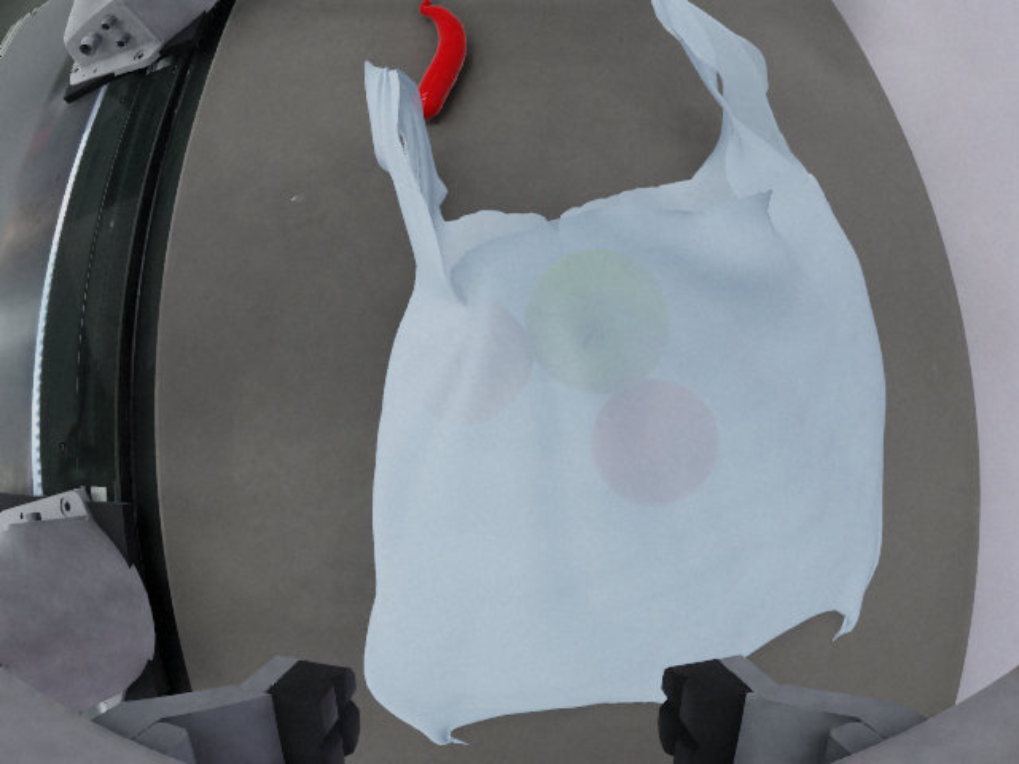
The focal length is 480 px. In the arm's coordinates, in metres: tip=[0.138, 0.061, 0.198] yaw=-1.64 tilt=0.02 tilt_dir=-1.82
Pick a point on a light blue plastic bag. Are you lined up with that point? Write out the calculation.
Light blue plastic bag: pixel (650, 444)
Spot straight below the gripper: (503, 558)
Gap right in the image ≈ 0.055 m
Gap up in the image ≈ 0.048 m
Image right, in the arm's axes = (cos(yaw), sin(yaw)) = (cos(-1.64), sin(-1.64)) = (-0.069, -0.998)
Image up, in the arm's axes = (-sin(yaw), cos(yaw)) = (0.998, -0.069)
Move = gap right × image right + gap up × image up = 0.055 × (-0.069, -0.998) + 0.048 × (0.998, -0.069) = (0.044, -0.058) m
New position = tip + move = (0.138, 0.061) + (0.044, -0.058) = (0.182, 0.003) m
Distance to move = √(0.044² + (-0.058)²) = 0.073 m
Lined up (within 0.02 m)? 0.073 ≥ 0.02, so no
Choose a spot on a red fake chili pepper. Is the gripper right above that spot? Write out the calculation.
Red fake chili pepper: pixel (438, 86)
Spot straight below the gripper: (503, 558)
Gap right in the image ≈ -0.045 m
Gap up in the image ≈ 0.305 m
Image right, in the arm's axes = (cos(yaw), sin(yaw)) = (cos(-1.64), sin(-1.64)) = (-0.069, -0.998)
Image up, in the arm's axes = (-sin(yaw), cos(yaw)) = (0.998, -0.069)
Move = gap right × image right + gap up × image up = -0.045 × (-0.069, -0.998) + 0.305 × (0.998, -0.069) = (0.307, 0.024) m
New position = tip + move = (0.138, 0.061) + (0.307, 0.024) = (0.445, 0.085) m
Distance to move = √(0.307² + 0.024²) = 0.308 m
Lined up (within 0.02 m)? 0.308 ≥ 0.02, so no
